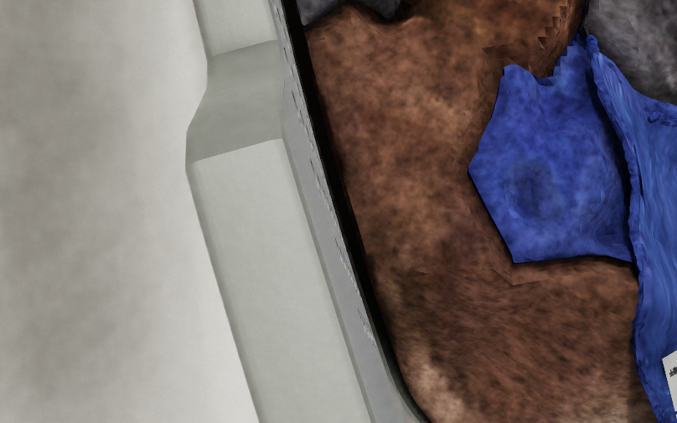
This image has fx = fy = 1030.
Can you tell how far the spot at pixel <529, 7> is from the camera (mm)? Answer: The range from the camera to the spot at pixel <529, 7> is 221 mm.
Going by depth from the camera, is the spot at pixel <59, 207> the nearer one relative to the spot at pixel <242, 215>? Return a boolean. Answer: False
Which one's nearer, the spot at pixel <588, 136> or the spot at pixel <144, 203>? Answer: From the camera's viewpoint, the closer of the spot at pixel <588, 136> and the spot at pixel <144, 203> is the spot at pixel <588, 136>.
how far away is the spot at pixel <553, 24> from the camera in this shot
Give it in mm. Answer: Looking through the camera, the spot at pixel <553, 24> is about 221 mm away.
How far are the spot at pixel <553, 24> and the spot at pixel <144, 203> from each other (mm)? Answer: Between the spot at pixel <553, 24> and the spot at pixel <144, 203>, the distance is 130 mm.
Tell me the distance between the camera and the spot at pixel <548, 18>. Give it in mm. Answer: The range from the camera to the spot at pixel <548, 18> is 220 mm.
I'm wondering how far the spot at pixel <588, 136> is from the spot at pixel <548, 18>. Give it in mm. Answer: The direct distance between the spot at pixel <548, 18> and the spot at pixel <588, 136> works out to 27 mm.
